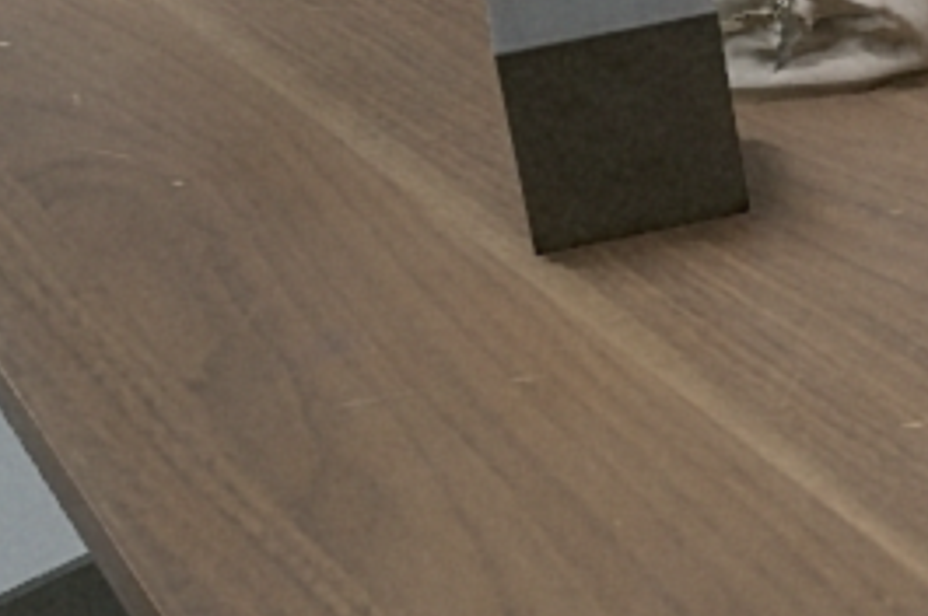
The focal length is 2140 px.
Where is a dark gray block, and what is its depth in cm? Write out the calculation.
Position in the image: (614, 71)
Opposite edges: (508, 120), (728, 76)
Span in the image = √((728 − 508)² + (120 − 76)²) = 224 px
True span ≈ 5.2 cm
Distance = focal length × true span / span in the image = 2140 × 5.2 / 224 = 49.7 cm
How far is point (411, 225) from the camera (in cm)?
53.5
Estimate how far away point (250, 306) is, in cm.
50.6
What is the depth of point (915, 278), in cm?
47.1
